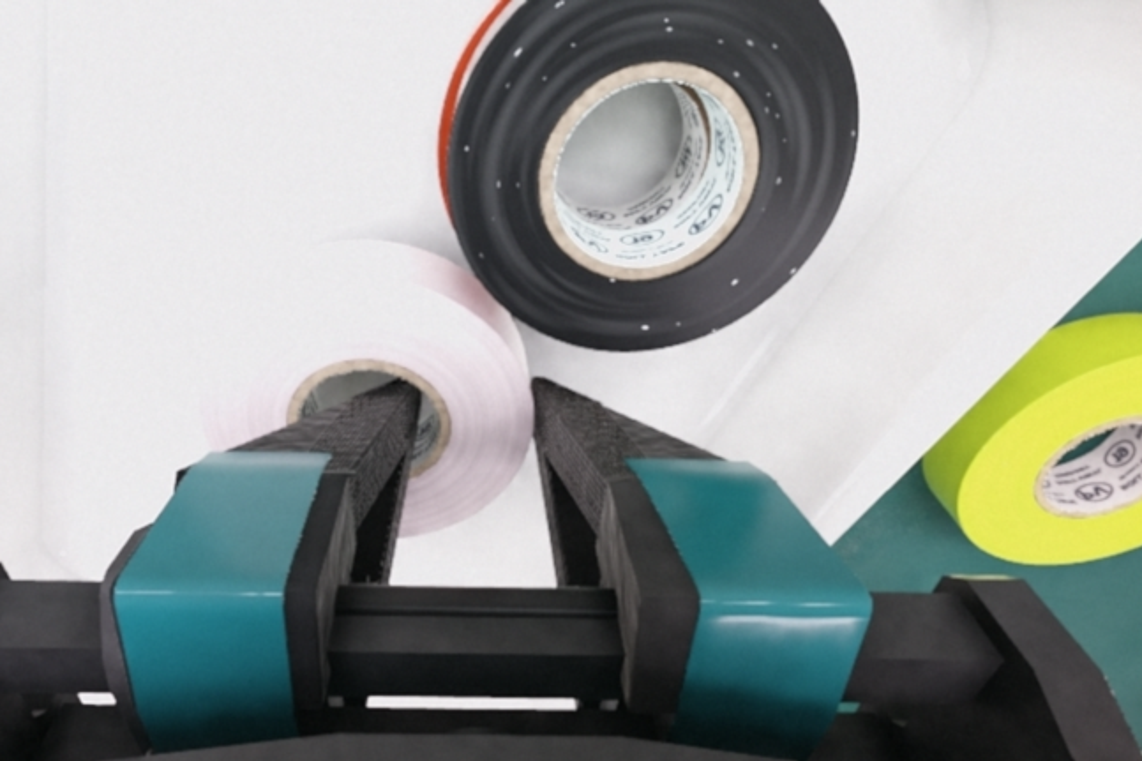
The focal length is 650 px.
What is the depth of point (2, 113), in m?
0.132
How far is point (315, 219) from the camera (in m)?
0.158
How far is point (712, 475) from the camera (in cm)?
9.3
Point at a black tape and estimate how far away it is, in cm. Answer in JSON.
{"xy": [793, 129], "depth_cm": 10.8}
